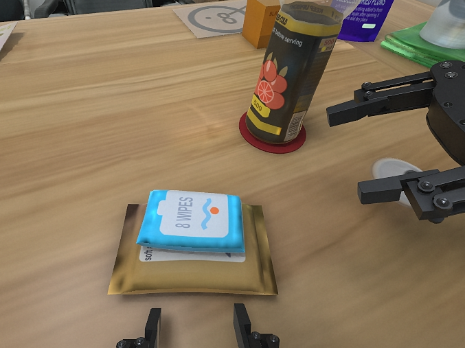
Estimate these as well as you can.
Say how far the tool tip is from the small light blue pack near x=218, y=226. Give it in metres. 0.064
Quick one: lateral offset from the jaws to the point at x=332, y=31? Give it in metres. Use signs: + is right. +0.120
How far does the hand have to reach forward to get level with the point at x=264, y=87? Give it in metres. 0.111
Tell me if the tool tip is pointed at the point at x=264, y=274 with no more than 0.032 m of miss. No.
By how much should the gripper move forward to bring its tips level with the point at x=264, y=274? Give it in metres. 0.024
Is the point at x=264, y=87 right of the gripper or left of it? right
